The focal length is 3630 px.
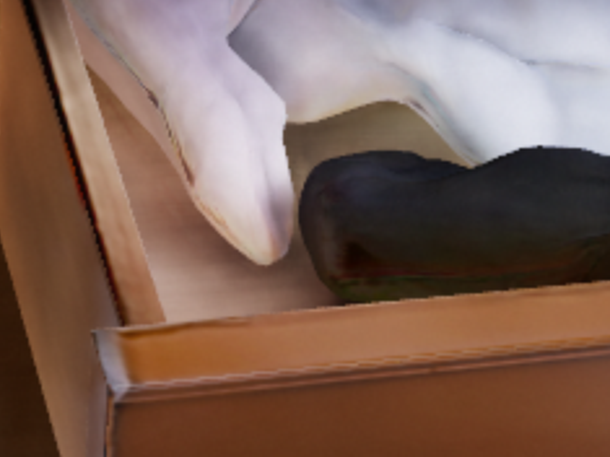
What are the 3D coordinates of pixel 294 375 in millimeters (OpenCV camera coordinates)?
(-2, 26, 642)

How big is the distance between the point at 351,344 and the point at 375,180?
135 mm

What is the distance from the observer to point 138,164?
33.19 inches

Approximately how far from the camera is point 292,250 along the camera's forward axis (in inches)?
32.35

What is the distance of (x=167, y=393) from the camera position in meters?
0.638

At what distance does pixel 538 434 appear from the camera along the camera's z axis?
666 mm

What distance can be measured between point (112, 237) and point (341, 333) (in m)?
0.078

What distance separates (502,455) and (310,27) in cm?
17.8

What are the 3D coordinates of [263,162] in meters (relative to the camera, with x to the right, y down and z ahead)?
(-0.009, -0.015, 0.813)

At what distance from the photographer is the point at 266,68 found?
82.9 centimetres

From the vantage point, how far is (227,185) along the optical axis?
0.799 meters

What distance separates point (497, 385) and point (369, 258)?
13.2 cm

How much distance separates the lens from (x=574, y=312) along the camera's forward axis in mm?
660

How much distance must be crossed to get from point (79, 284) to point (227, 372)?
0.329ft

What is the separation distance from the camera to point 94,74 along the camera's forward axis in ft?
2.855

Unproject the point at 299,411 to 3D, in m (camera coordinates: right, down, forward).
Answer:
(-0.001, 0.033, 0.648)

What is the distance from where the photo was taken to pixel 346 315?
655 mm

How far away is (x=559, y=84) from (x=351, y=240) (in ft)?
0.242
